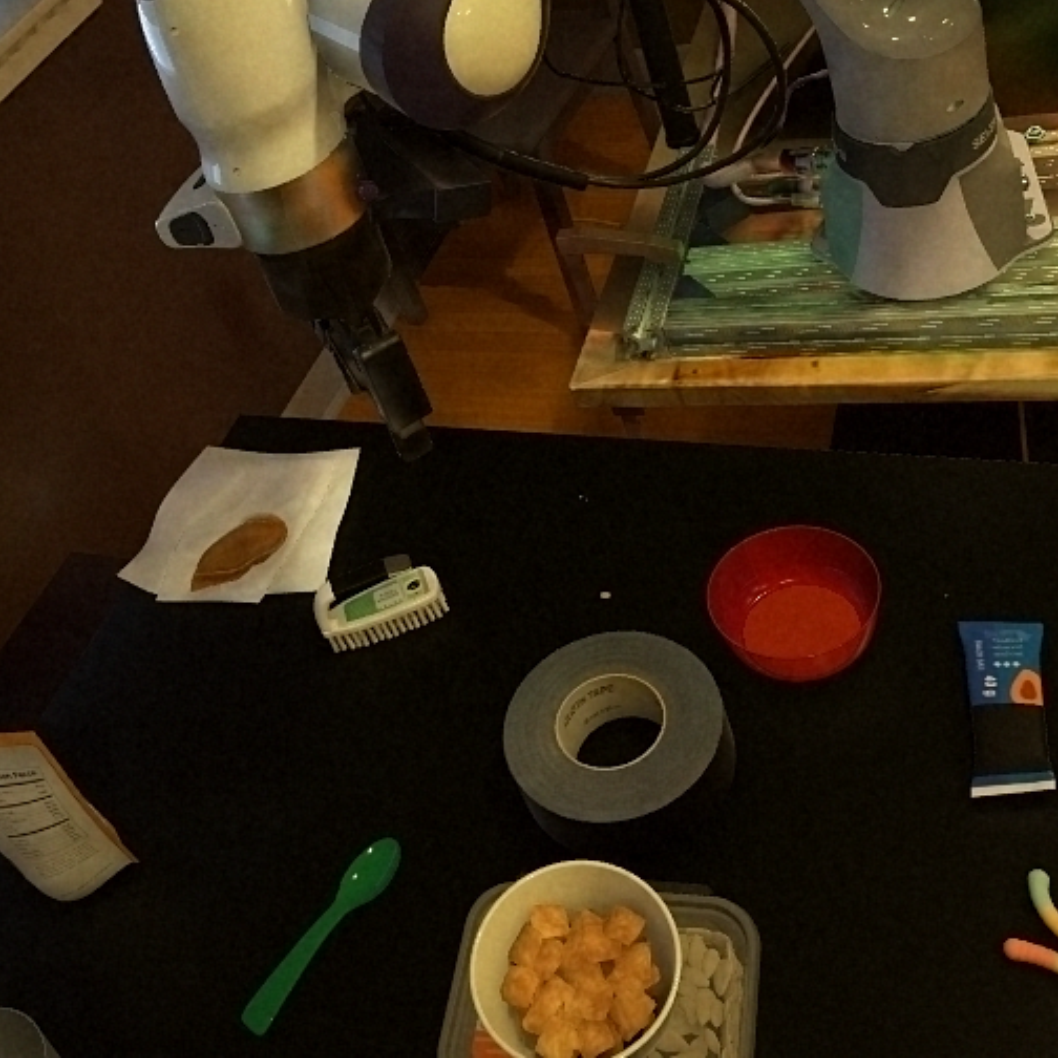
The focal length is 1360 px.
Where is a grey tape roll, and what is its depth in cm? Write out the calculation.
Pixel: (689, 781)
Edges: (571, 642), (673, 847)
Size in pixels = sqrt((673 - 571)^2 + (847 - 642)^2) = 229 px
Real size ≈ 16.0 cm
Depth = focal length * real size / size in pixels = 1360 * 16.0 / 229 = 95.0 cm
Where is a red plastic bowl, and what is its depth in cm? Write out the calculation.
Pixel: (796, 595)
Edges: (707, 590), (876, 614)
Size in pixels = sqrt((876 - 707)^2 + (614 - 590)^2) = 171 px
Real size ≈ 12.2 cm
Depth = focal length * real size / size in pixels = 1360 * 12.2 / 171 = 97.0 cm
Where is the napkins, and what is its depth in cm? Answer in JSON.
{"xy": [267, 481], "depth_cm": 132.6}
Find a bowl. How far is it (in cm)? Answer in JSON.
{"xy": [530, 891], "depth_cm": 77.9}
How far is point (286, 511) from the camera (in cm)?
128.0
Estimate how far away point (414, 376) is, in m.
0.814
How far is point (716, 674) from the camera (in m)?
0.994
